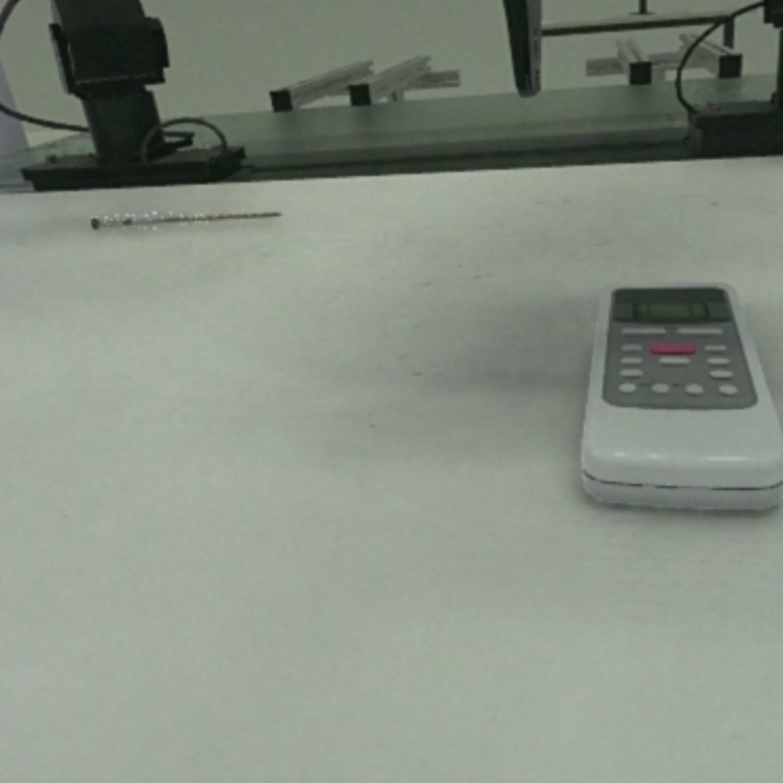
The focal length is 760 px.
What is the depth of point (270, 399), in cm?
27.8
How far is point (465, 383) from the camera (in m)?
0.28
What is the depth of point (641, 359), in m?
0.25
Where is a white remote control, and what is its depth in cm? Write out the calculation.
Location: (675, 385)
Opposite edges: (590, 385), (765, 385)
Size in the image = 765 - 590 = 175 px
Actual size: about 5.2 cm
Depth = focal length * actual size / size in the image = 760 * 5.2 / 175 = 22.6 cm
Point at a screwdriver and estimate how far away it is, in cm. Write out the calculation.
Location: (149, 221)
Opposite edges: (91, 223), (281, 215)
Size in the image = sqrt((281 - 91)^2 + (223 - 215)^2) = 190 px
Actual size: about 13.6 cm
Depth = focal length * actual size / size in the image = 760 * 13.6 / 190 = 54.4 cm
